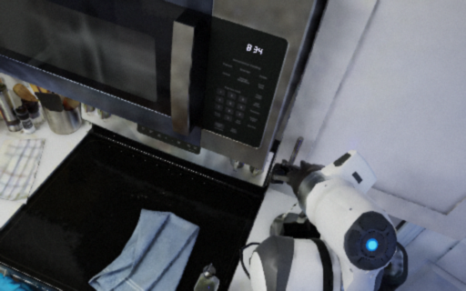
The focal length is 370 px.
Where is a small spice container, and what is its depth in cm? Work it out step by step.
Position in the image: (29, 128)
Endpoints: (19, 106), (32, 133)
Span in the image = sqrt((32 - 19)**2 + (133 - 106)**2) = 30 px
Physical span ~ 12.3 cm
Depth = focal length * physical span / span in the image = 370 * 12.3 / 30 = 151.7 cm
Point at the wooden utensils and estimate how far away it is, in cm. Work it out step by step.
Position in the image: (20, 91)
Endpoints: (14, 85), (31, 100)
Span in the image = sqrt((31 - 14)**2 + (100 - 85)**2) = 23 px
Physical span ~ 7.9 cm
Depth = focal length * physical span / span in the image = 370 * 7.9 / 23 = 127.1 cm
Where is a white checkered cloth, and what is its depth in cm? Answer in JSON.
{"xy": [21, 167], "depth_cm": 135.9}
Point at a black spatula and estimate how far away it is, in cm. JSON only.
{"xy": [53, 100], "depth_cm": 128.6}
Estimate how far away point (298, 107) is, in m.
0.733
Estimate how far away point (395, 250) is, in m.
0.458
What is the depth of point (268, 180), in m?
1.471
